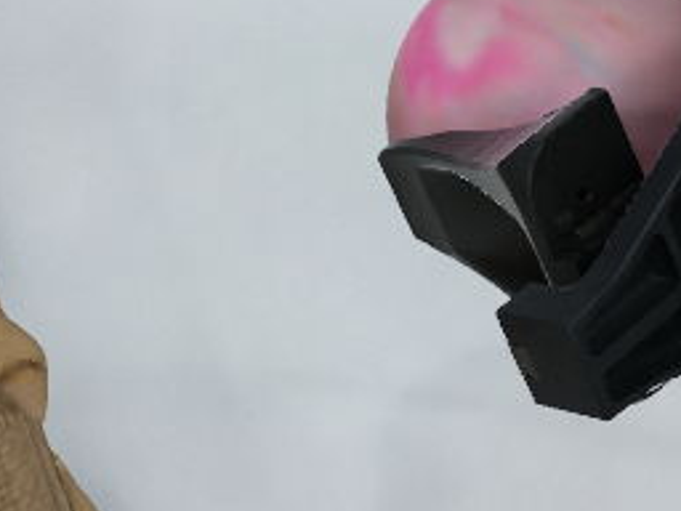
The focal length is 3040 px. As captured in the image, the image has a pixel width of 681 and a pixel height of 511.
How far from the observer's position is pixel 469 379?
28.38 inches

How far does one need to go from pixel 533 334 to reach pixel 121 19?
0.308 meters

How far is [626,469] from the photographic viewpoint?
0.706 metres

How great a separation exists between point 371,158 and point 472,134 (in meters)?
0.203

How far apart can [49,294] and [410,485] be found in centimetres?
10.2

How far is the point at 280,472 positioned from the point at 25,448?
11.3cm

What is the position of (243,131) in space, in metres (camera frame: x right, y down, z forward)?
(-0.024, -0.031, 0.767)

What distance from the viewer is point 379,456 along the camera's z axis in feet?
2.319

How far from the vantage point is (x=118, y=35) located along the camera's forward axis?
78.5cm

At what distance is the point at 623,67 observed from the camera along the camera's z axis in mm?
563

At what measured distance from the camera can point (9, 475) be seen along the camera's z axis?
1.972 ft

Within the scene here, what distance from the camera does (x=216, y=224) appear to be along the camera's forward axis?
748mm

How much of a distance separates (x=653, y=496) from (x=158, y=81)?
172 mm

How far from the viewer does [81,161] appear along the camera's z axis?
2.492ft

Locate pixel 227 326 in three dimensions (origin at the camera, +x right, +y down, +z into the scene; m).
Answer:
(-0.027, 0.017, 0.729)

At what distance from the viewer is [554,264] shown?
0.520m

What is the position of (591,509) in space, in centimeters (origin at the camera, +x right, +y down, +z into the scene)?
(5.8, 5.8, 69.9)

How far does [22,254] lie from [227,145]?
60mm
